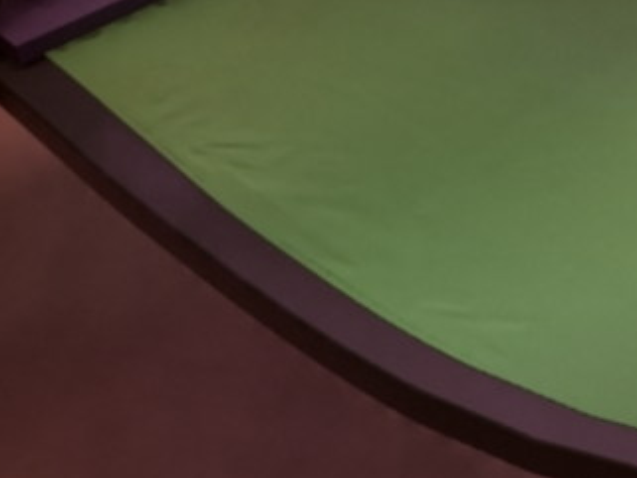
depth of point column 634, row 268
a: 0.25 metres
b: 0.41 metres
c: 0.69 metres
c

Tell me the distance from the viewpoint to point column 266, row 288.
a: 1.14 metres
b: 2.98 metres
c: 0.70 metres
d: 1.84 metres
c

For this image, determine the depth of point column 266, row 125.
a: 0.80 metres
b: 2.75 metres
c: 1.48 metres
a

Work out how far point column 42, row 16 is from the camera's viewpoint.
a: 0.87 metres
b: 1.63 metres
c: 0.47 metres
a

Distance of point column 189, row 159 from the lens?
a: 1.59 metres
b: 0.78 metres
b

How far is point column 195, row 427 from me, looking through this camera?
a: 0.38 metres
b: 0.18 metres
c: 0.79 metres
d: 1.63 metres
d

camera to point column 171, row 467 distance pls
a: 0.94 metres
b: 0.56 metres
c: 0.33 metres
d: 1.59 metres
d

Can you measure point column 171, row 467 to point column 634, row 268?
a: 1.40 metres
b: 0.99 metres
b

